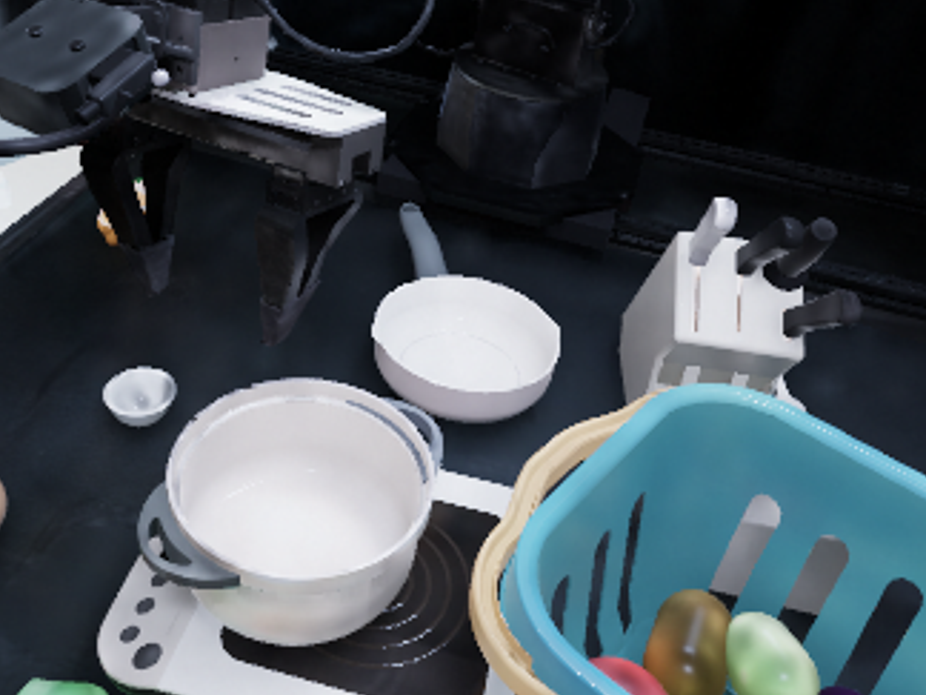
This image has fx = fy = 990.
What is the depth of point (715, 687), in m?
0.427
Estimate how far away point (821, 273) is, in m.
0.747
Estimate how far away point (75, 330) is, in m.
0.629
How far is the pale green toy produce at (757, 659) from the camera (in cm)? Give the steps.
Physical span: about 3.5 cm
Opposite edges: (725, 659), (810, 659)
Span in pixels = 810 - 725 = 85 px
Distance from the camera = focal length * physical span / span in pixels = 990 * 3.5 / 85 = 40.8 cm
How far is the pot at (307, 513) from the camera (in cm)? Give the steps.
Physical span: about 12.0 cm
Opposite edges: (244, 634), (329, 380)
Span in pixels = sqrt((329 - 244)^2 + (634 - 380)^2) = 268 px
Distance from the camera = focal length * physical span / span in pixels = 990 * 12.0 / 268 = 44.3 cm
